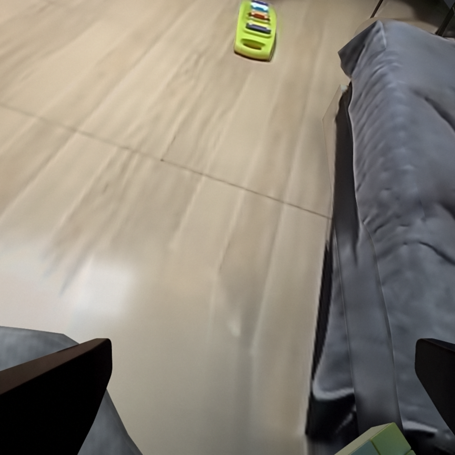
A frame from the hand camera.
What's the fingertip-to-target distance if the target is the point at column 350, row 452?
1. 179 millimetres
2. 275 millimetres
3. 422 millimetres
2
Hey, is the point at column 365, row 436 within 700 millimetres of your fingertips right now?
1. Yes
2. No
1
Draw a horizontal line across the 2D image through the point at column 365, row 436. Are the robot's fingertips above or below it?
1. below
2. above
2
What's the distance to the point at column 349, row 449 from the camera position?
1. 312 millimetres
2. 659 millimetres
1
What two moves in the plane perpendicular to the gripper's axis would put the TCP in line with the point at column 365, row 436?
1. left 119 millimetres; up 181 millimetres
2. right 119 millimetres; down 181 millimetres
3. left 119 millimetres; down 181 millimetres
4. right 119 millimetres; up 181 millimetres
2
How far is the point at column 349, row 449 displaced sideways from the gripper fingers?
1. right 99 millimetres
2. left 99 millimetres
1
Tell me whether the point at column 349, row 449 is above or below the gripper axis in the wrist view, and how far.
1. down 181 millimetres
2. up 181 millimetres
1
